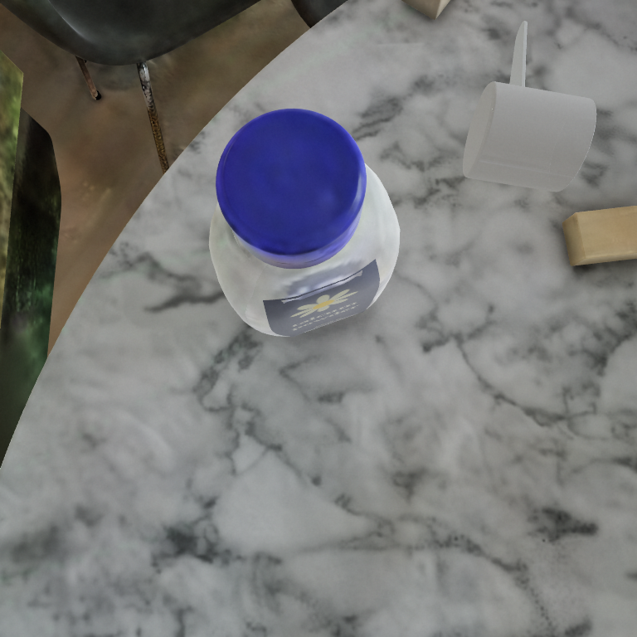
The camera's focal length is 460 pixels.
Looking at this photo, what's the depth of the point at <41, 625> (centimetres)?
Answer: Around 23.3 cm.
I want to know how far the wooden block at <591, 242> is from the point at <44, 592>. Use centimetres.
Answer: It's about 32.8 cm.
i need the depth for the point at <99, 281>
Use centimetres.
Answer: It's 25.9 cm away.
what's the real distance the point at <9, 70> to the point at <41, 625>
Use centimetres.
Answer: The distance is about 35.0 cm.
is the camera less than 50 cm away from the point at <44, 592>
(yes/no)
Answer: yes
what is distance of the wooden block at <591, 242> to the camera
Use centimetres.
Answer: The camera is 23.4 cm from the wooden block at <591, 242>.
